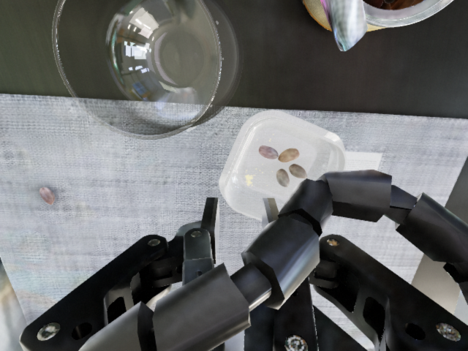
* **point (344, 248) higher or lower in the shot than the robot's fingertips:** Lower
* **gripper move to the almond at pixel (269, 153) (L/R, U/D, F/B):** 0.03 meters right; 0.02 meters up; 0.07 meters forward
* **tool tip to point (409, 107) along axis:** 0.08 meters
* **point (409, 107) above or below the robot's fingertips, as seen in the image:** Above
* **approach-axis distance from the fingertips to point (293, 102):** 0.08 meters
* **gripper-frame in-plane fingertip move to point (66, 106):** 0.14 meters left; 0.05 meters up
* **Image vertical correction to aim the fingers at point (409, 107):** Up
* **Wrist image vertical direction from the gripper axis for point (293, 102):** Up
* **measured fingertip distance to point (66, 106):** 0.17 meters
